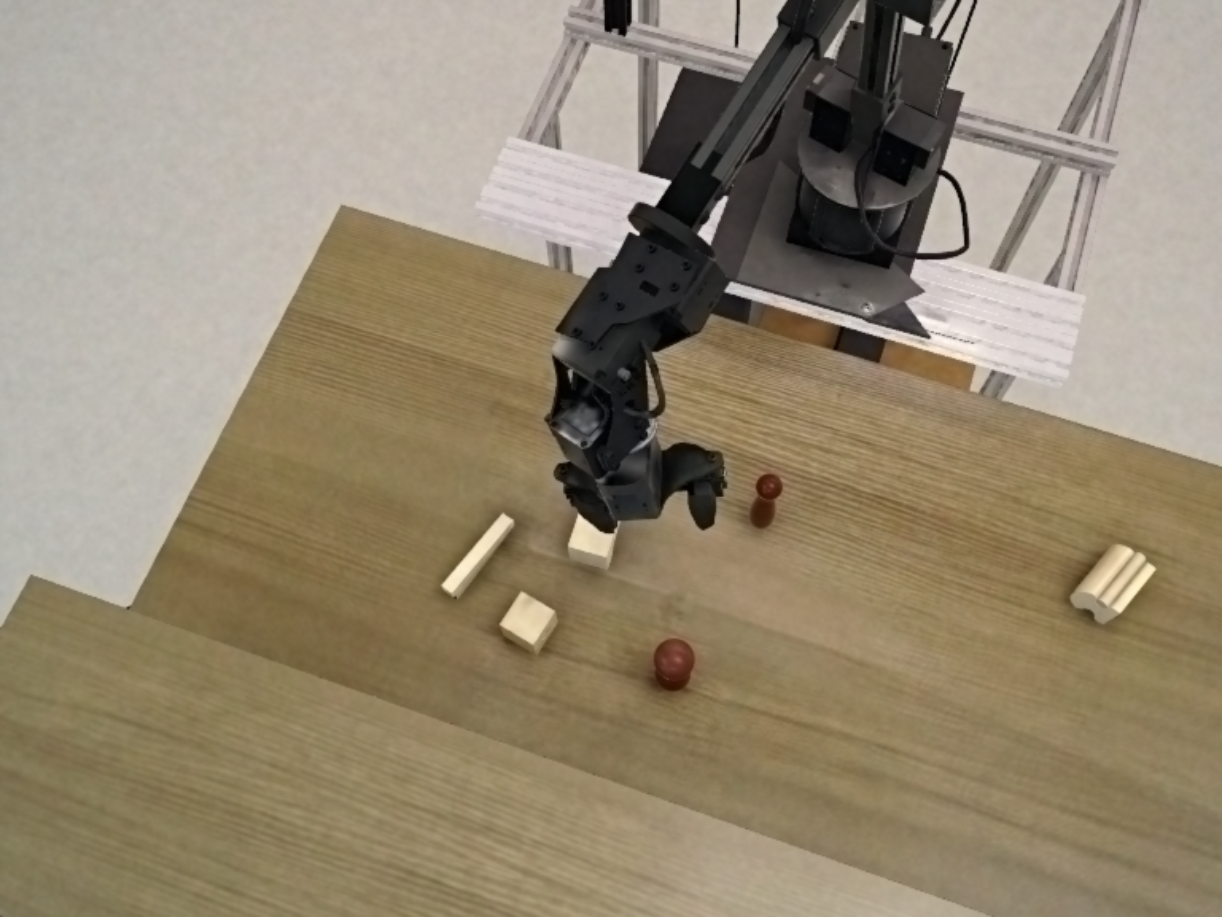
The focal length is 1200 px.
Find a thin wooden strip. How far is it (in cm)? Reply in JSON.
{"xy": [459, 577], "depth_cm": 85.0}
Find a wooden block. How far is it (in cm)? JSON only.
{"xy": [532, 628], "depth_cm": 82.4}
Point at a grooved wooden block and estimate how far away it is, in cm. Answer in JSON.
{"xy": [1087, 591], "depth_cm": 82.5}
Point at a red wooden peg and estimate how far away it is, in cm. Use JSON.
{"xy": [677, 666], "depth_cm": 78.4}
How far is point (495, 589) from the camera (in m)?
0.867
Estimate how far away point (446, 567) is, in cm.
87.4
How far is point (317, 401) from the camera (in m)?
0.930
